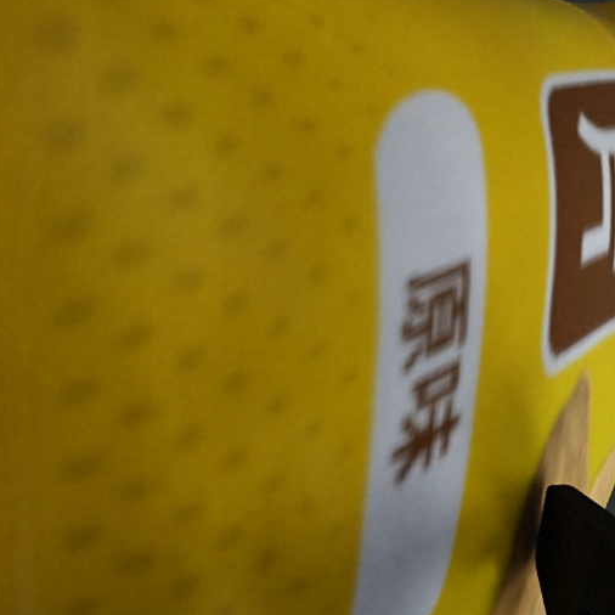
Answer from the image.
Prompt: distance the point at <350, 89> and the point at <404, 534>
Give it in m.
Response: 0.047 metres.

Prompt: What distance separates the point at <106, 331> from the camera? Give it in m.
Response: 0.061 metres.

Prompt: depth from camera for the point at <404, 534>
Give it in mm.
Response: 87 millimetres.

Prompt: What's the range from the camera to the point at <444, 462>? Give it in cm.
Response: 8.8 centimetres.

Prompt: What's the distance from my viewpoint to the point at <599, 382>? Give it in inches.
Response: 4.8 inches.

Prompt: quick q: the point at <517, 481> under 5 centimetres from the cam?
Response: No.

